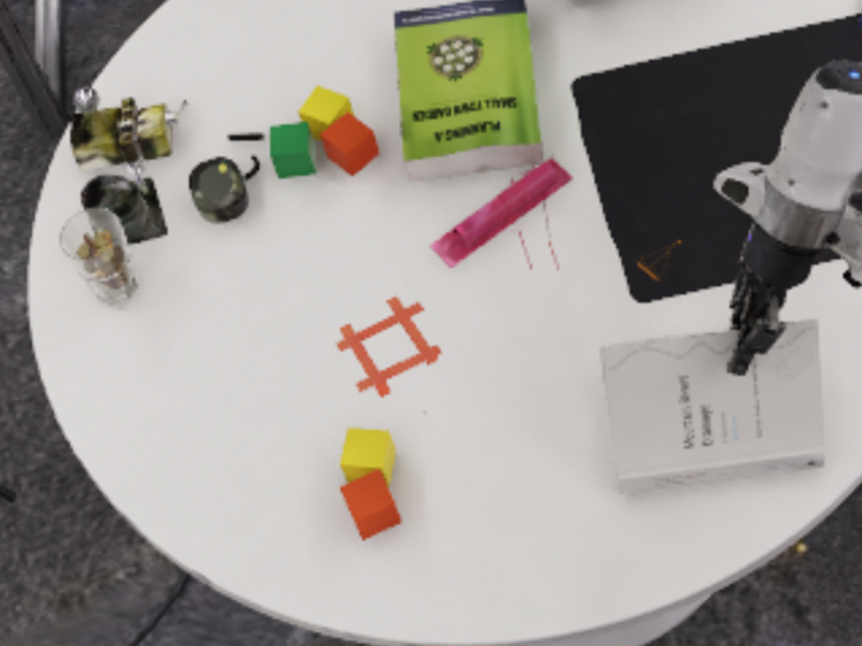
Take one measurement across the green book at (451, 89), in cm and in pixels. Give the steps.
True span: about 17.6 cm
Edges: (400, 95), (534, 80)
Apparent span = sqrt((534 - 400)^2 + (95 - 80)^2) = 135 px
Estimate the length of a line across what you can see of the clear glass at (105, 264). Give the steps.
True span: about 12.7 cm
Edges: (79, 210), (124, 301)
Apparent span = sqrt((124 - 79)^2 + (301 - 210)^2) = 102 px
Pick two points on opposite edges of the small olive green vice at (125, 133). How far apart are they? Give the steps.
True span: about 13.2 cm
Edges: (70, 126), (172, 140)
Apparent span = sqrt((172 - 70)^2 + (140 - 126)^2) = 103 px
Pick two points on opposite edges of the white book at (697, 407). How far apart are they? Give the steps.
True span: about 23.4 cm
Edges: (611, 419), (821, 391)
Apparent span = sqrt((821 - 611)^2 + (419 - 391)^2) = 212 px
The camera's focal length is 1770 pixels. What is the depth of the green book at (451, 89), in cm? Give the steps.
Depth = focal length * true span / apparent span = 1770 * 17.6 / 135 = 230.8 cm
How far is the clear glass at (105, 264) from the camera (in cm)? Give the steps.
Depth = focal length * true span / apparent span = 1770 * 12.7 / 102 = 220.4 cm
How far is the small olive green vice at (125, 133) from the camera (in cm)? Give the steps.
Depth = focal length * true span / apparent span = 1770 * 13.2 / 103 = 226.8 cm
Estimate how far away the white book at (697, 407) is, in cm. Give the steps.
Depth = focal length * true span / apparent span = 1770 * 23.4 / 212 = 195.4 cm
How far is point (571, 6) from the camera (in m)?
2.424
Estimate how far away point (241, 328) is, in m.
2.184
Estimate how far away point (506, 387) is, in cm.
211.3
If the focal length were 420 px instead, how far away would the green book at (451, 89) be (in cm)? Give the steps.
Depth = focal length * true span / apparent span = 420 * 17.6 / 135 = 54.8 cm
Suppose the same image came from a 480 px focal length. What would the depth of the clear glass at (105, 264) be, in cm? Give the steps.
Depth = focal length * true span / apparent span = 480 * 12.7 / 102 = 59.8 cm
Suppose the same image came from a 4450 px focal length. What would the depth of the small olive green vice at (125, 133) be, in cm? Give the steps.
Depth = focal length * true span / apparent span = 4450 * 13.2 / 103 = 570.3 cm
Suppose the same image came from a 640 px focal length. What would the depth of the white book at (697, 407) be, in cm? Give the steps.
Depth = focal length * true span / apparent span = 640 * 23.4 / 212 = 70.6 cm
